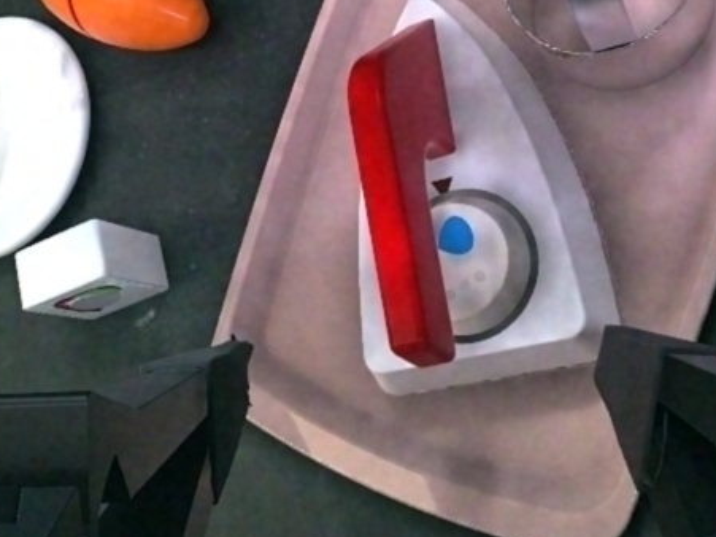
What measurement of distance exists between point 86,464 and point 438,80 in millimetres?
200

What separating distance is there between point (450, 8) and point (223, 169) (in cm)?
10.6

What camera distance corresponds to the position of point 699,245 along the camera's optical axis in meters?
0.273

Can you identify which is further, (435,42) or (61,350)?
(61,350)

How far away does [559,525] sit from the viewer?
275 millimetres

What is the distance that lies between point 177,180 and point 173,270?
34 mm

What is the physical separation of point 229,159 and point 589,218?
0.137m

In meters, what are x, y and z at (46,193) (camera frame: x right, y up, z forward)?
(-0.120, 0.029, 0.382)

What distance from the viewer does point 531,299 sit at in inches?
10.63

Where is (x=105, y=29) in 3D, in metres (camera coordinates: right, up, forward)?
(-0.091, 0.086, 0.357)

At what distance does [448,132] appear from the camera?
0.923 feet

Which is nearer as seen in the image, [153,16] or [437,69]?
[437,69]

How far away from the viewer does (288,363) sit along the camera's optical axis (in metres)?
0.332

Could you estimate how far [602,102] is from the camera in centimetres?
29.7

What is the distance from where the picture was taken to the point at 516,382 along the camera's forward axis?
296 mm

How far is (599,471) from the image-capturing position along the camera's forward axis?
281 mm

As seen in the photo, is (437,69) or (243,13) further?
(243,13)

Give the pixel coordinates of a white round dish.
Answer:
[23,153]
